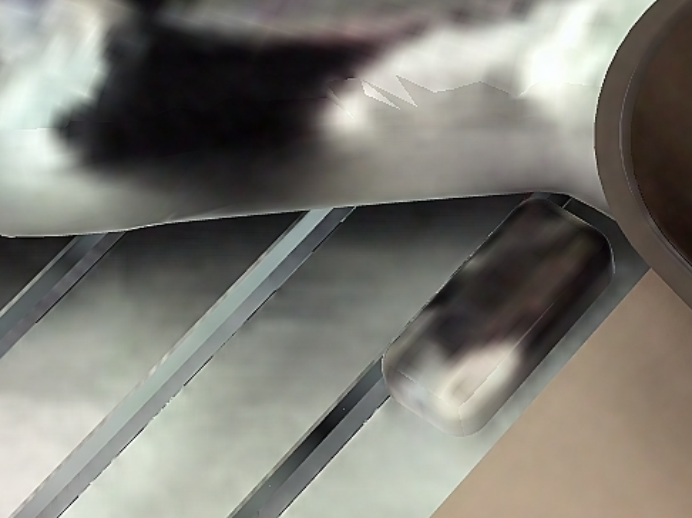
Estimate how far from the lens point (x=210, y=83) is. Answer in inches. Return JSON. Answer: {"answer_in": 19.4}
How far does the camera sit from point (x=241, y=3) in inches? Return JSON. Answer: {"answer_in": 19.7}
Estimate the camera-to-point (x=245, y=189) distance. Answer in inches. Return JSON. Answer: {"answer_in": 20.0}
